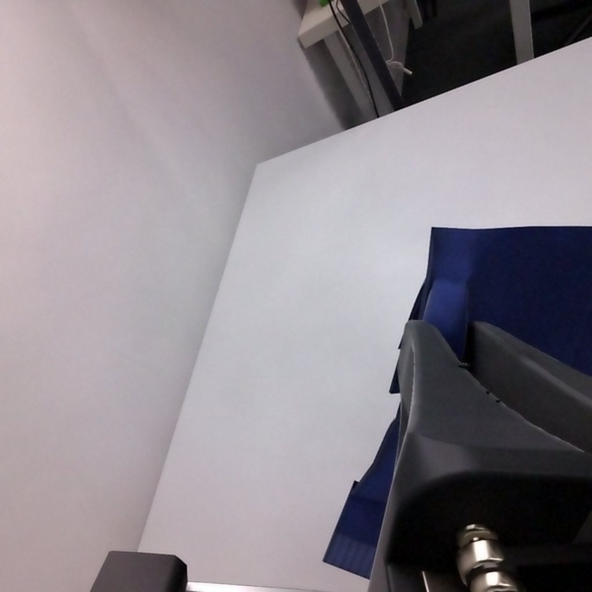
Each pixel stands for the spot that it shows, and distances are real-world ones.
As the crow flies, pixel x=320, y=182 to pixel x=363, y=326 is 329 mm.
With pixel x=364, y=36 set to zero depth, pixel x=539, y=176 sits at -124 mm.
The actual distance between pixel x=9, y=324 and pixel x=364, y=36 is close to 668 mm.
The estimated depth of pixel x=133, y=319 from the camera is 590 mm.
